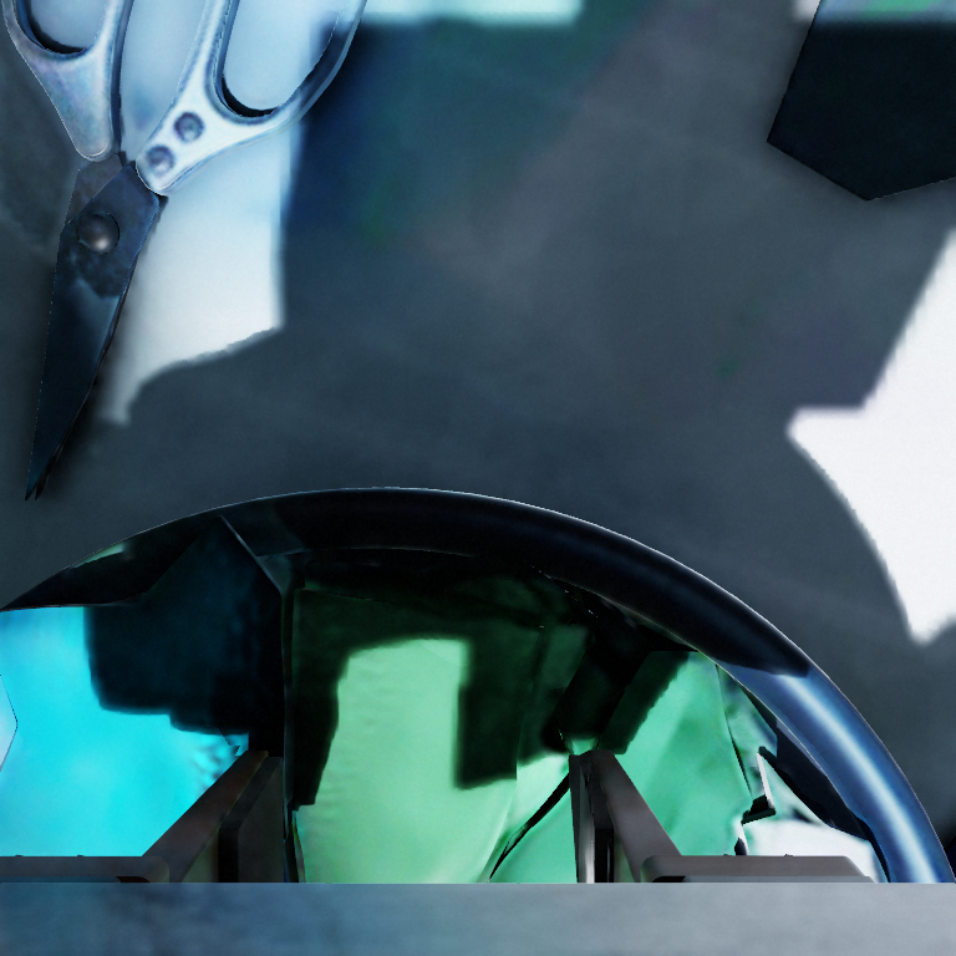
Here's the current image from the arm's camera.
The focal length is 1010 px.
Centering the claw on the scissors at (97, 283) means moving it nine centimetres left and eleven centimetres up.
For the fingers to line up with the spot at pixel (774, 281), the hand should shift nine centimetres right.
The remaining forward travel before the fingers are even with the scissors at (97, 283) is nine centimetres.
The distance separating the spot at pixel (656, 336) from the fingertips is fifteen centimetres.
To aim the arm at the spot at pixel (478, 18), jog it one centimetre right and eighteen centimetres up.
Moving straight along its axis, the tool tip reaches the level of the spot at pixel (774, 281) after nine centimetres.
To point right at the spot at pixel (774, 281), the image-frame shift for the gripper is up.
